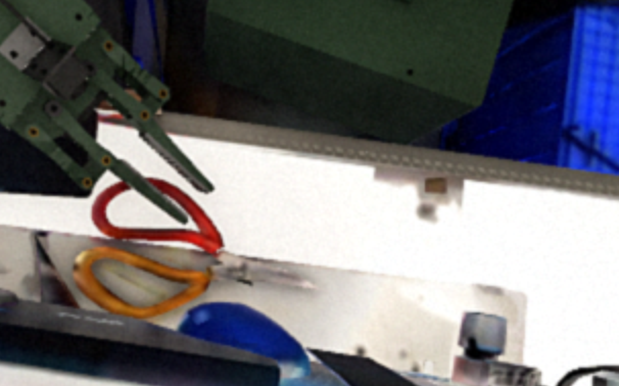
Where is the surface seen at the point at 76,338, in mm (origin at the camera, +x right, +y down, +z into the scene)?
(-78, 48, 120)

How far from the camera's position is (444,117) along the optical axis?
971 mm

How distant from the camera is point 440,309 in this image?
0.393m

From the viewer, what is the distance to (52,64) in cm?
21.5

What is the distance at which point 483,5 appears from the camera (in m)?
0.949

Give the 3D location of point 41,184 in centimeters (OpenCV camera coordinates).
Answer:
(-22.0, -0.7, 30.0)

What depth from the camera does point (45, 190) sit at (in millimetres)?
300

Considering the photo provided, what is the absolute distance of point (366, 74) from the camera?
2.887 feet

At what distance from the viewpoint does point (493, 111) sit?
109.5 cm

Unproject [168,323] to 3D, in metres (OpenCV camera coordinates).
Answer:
(-0.121, 0.109, 0.320)

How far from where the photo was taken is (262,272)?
340 mm

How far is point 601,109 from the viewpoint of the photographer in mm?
939
